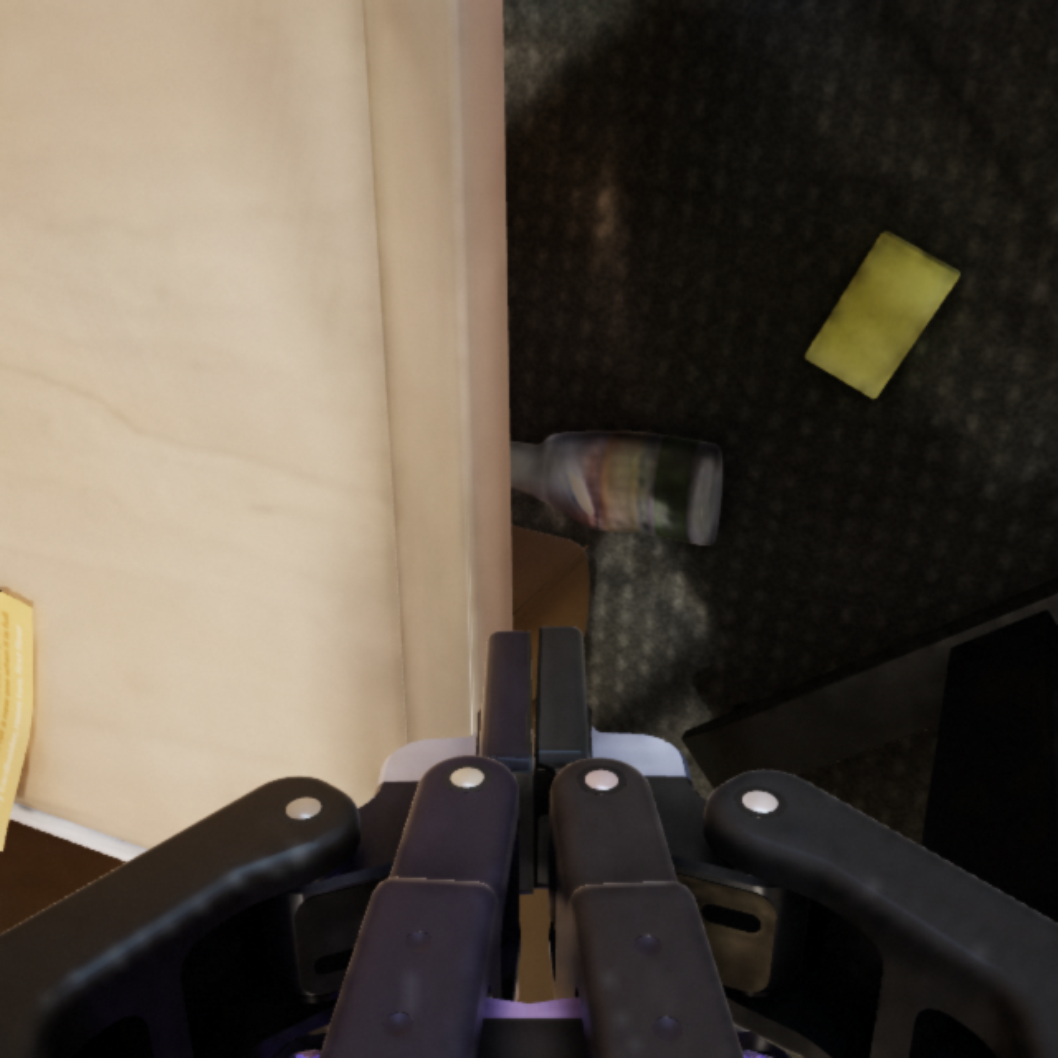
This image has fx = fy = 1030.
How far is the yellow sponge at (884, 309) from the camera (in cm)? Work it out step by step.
Physical size ≈ 11.5 cm
Endpoints: (841, 380), (922, 251)
Size in the image = sqrt((922 - 841)^2 + (380 - 251)^2) = 152 px
Depth = focal length * physical size / size in the image = 1030 * 11.5 / 152 = 77.9 cm
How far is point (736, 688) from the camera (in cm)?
100.7
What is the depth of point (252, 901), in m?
0.107
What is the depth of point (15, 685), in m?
0.313
